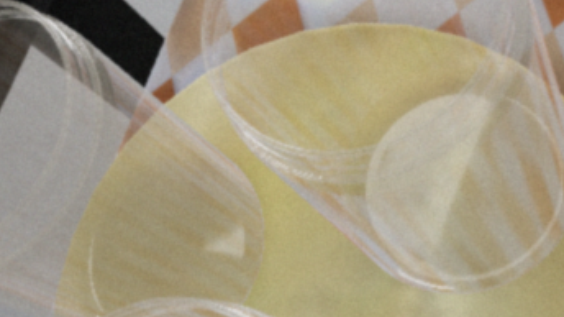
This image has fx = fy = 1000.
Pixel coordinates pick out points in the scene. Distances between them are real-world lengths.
1. Give me the direct distance from point (100, 48) to point (261, 303).
around 246 mm
2. For this image, determine the depth of point (364, 280).
around 350 mm
3. Along the viewing direction, how far away is point (263, 212)?
around 372 mm
4. Not the pixel distance, the real one: how far is point (212, 132) from point (263, 212)?
around 41 mm
5. Which has more distance from the camera: point (100, 48) or point (261, 303)?
point (100, 48)
6. Along the viewing direction, how far away is point (313, 303)?
around 353 mm
7. How far away does point (212, 132) sit from the point where this was shot?
around 391 mm
